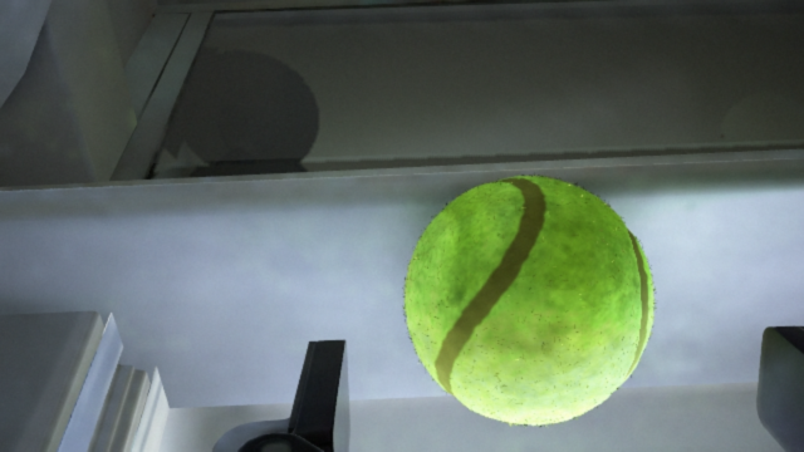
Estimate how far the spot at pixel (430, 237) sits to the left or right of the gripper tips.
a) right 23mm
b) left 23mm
b
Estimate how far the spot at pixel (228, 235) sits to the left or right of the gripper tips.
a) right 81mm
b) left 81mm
b
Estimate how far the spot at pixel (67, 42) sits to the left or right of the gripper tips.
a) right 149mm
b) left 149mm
b
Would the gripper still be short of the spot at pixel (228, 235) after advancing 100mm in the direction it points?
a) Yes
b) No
b
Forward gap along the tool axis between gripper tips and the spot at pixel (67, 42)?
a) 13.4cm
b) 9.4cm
a
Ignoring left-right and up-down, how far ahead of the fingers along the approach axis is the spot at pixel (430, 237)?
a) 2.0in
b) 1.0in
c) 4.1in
b
